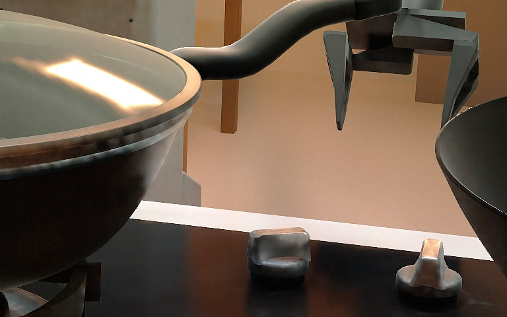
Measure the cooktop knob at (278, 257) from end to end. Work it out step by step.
Actual size ≈ 4.0 cm
Opposite edges: (247, 260), (310, 256)
Size in pixels = √((310 - 247)² + (260 - 256)²) = 63 px
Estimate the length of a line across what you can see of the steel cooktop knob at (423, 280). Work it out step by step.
Actual size ≈ 3.6 cm
Opposite edges: (398, 294), (447, 267)
Size in pixels = √((447 - 398)² + (294 - 267)²) = 56 px
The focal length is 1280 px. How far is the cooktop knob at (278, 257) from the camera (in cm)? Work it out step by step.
Depth = focal length · actual size / size in pixels = 1280 · 4.0 / 63 = 81.3 cm
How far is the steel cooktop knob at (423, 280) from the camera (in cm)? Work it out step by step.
Depth = focal length · actual size / size in pixels = 1280 · 3.6 / 56 = 82.3 cm
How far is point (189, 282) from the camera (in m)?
0.798
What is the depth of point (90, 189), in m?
0.586
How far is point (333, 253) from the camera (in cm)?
86.3
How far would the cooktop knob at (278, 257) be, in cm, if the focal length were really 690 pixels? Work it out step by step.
Depth = focal length · actual size / size in pixels = 690 · 4.0 / 63 = 43.8 cm
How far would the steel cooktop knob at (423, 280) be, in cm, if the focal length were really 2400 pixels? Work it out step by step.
Depth = focal length · actual size / size in pixels = 2400 · 3.6 / 56 = 154.3 cm
